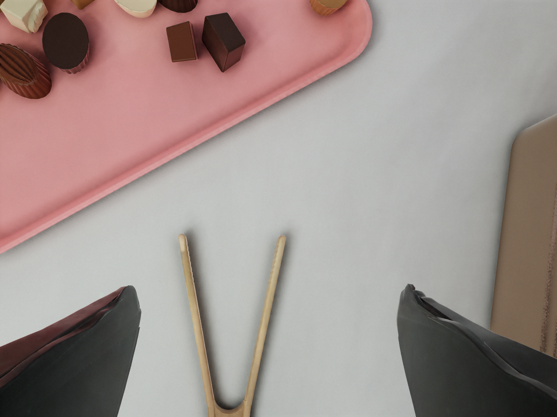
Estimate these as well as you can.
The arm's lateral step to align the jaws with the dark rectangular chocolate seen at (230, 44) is 3 centimeters left.
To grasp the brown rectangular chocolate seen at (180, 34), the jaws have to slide left.
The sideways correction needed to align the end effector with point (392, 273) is 8 centimeters right.
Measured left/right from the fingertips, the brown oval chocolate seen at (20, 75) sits 15 centimeters left.
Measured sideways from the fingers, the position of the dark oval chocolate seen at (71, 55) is 12 centimeters left.
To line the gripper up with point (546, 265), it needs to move 15 centimeters right.
